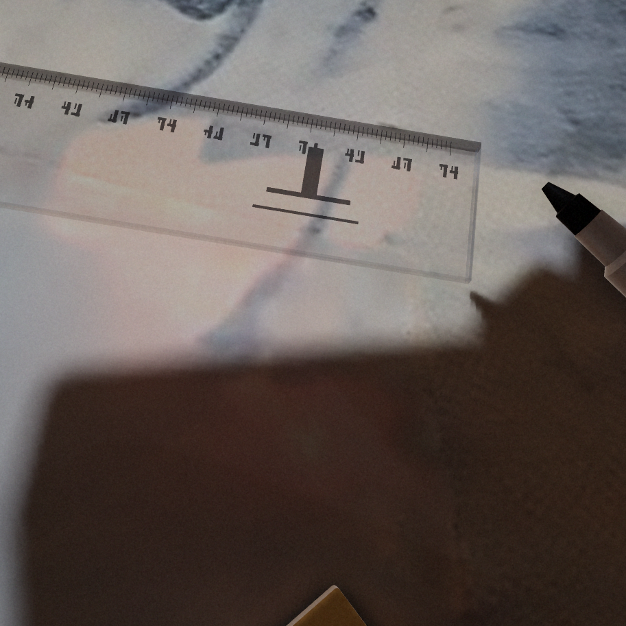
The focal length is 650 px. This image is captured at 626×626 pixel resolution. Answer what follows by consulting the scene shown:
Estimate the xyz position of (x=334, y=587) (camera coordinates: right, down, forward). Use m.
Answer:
(0.003, 0.043, 0.102)

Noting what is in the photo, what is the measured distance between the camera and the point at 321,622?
9.9cm

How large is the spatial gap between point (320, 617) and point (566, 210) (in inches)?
2.75

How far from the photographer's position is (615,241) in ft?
0.295

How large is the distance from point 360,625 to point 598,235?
6.7 centimetres

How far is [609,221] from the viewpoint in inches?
3.56

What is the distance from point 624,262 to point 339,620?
66 mm

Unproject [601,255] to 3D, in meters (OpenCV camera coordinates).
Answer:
(0.040, -0.008, 0.091)

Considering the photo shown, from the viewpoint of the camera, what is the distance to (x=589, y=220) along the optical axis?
9.1cm

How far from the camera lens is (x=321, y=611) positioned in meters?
0.100

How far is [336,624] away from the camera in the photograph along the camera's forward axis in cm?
9.9

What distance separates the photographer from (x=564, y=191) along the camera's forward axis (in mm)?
93

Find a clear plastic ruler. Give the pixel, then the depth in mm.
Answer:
[328,206], 123 mm

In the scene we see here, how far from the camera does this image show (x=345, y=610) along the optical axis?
3.94 inches
